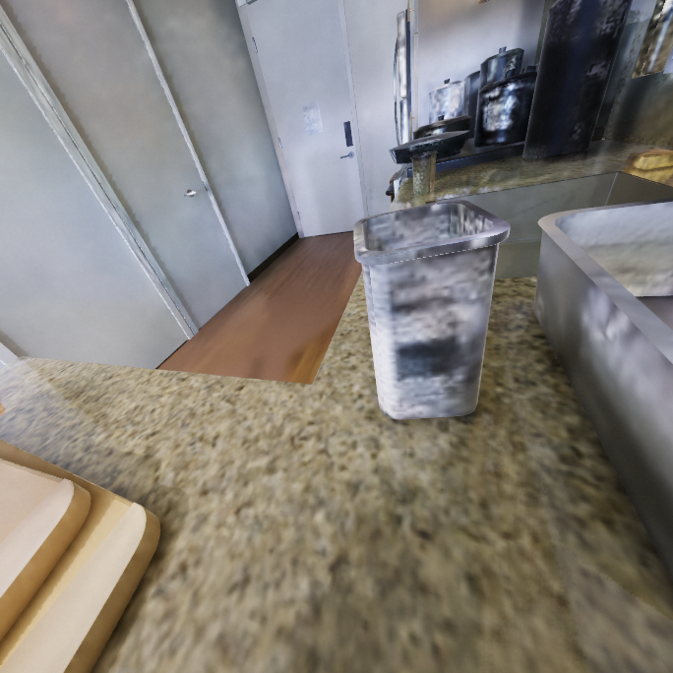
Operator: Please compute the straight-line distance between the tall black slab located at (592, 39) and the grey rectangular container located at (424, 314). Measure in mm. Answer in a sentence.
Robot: They're about 1055 mm apart.
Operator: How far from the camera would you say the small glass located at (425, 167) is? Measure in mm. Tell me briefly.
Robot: Looks like 745 mm.
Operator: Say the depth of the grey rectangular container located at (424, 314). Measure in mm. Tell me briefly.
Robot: Approximately 148 mm.
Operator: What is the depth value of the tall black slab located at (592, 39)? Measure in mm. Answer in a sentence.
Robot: The camera is 665 mm from the tall black slab located at (592, 39).
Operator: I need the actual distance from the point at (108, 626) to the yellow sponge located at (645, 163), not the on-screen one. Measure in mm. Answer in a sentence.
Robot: It comes to 973 mm.
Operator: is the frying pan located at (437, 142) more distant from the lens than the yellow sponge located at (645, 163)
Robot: yes
